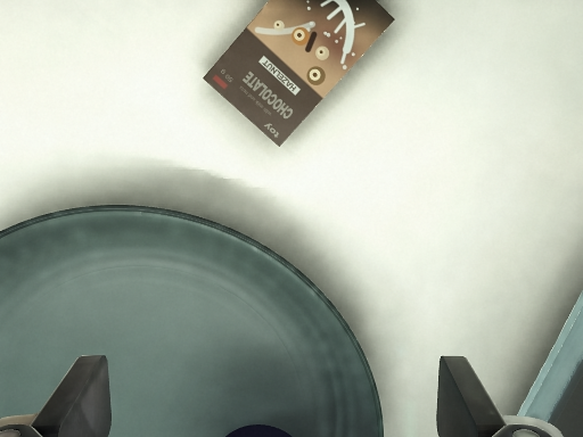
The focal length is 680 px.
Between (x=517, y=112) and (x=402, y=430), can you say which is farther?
(x=402, y=430)

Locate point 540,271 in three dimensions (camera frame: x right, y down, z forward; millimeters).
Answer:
(130, 28, 353)

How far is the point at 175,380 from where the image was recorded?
14.35 inches

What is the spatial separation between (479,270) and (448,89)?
0.096 metres

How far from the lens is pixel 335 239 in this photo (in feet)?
1.147

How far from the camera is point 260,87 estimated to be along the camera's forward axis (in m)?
0.312

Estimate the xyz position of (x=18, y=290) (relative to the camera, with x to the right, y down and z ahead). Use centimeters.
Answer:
(-14.2, 3.8, 35.1)

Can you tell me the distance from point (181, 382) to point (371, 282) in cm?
11.6

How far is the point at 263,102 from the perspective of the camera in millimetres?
314

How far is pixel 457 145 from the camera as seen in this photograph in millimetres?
336

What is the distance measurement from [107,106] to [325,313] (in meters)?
0.148

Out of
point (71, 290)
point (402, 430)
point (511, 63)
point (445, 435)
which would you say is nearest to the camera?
point (445, 435)

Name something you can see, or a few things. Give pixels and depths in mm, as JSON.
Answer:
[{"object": "small brown box", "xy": [297, 63], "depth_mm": 309}]

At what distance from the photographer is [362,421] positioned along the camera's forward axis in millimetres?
352

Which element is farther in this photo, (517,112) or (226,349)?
(226,349)

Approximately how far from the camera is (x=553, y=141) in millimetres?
335

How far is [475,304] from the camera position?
358 mm

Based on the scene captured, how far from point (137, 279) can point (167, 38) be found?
4.82 inches
